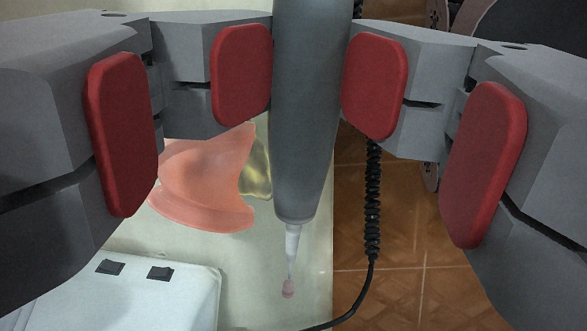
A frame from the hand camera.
### Which would the camera see as farther away: the grey rotary handpiece located at (295,25) or the black coiled cord located at (371,227)?
the black coiled cord

### Is the point at (224,201) or is the point at (557,211) the farther one from the camera?
the point at (224,201)

### Next, the distance between the point at (367,110) and the black coiled cord located at (371,227). Report lengths in cm.
19.0 cm

### depth check: the point at (289,124) beyond the point at (338,319)?
no

